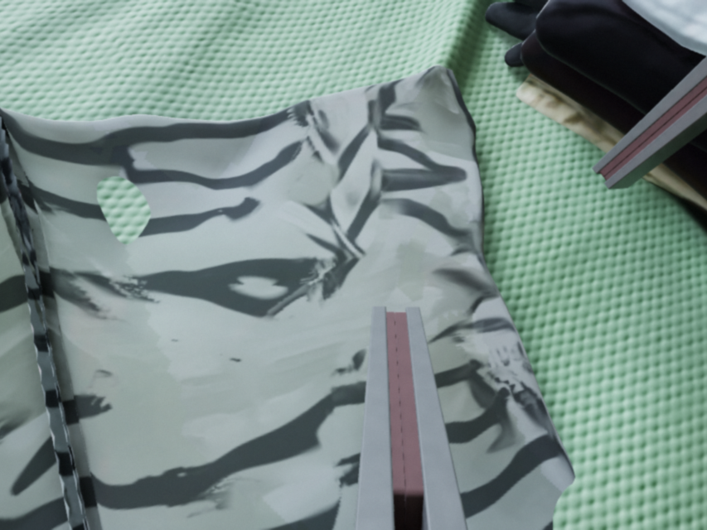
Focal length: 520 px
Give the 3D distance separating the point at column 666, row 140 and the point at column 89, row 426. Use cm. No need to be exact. 26 centimeters
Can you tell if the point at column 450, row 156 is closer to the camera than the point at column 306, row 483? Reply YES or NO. NO
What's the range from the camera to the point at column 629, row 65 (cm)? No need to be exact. 26 centimeters
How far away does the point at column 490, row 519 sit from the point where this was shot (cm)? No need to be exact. 22 centimeters
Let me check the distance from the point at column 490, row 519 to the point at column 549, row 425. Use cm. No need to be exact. 5 centimeters
